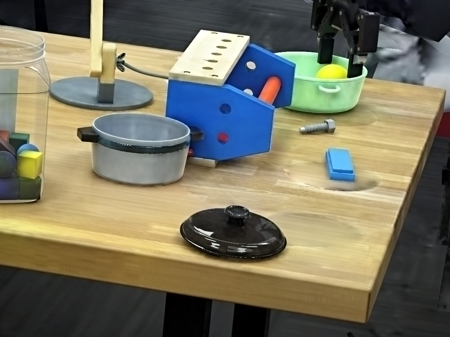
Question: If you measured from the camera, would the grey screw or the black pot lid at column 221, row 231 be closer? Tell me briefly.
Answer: The black pot lid is in front.

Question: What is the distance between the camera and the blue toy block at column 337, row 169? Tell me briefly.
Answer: Approximately 2.50 meters.

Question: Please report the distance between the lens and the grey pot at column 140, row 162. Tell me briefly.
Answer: The depth is 2.39 meters.

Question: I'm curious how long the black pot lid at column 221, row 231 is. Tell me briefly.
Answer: I'd say 0.12 meters.

